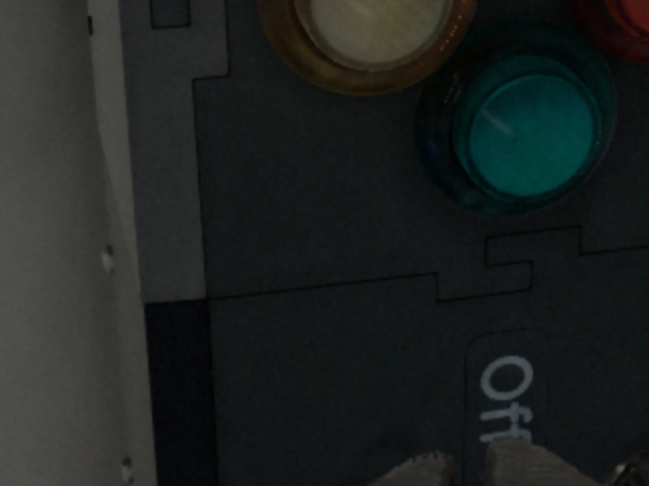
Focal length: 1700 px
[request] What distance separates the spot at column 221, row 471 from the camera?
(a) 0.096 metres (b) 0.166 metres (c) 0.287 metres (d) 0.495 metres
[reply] c
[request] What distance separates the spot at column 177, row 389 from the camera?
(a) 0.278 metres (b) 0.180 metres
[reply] a
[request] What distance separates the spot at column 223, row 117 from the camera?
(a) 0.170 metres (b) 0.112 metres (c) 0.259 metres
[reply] c
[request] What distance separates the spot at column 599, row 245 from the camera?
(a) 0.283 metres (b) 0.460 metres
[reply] a
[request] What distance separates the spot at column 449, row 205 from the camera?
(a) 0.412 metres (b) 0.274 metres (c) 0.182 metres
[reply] b
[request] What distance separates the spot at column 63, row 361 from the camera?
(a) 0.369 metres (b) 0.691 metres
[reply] a
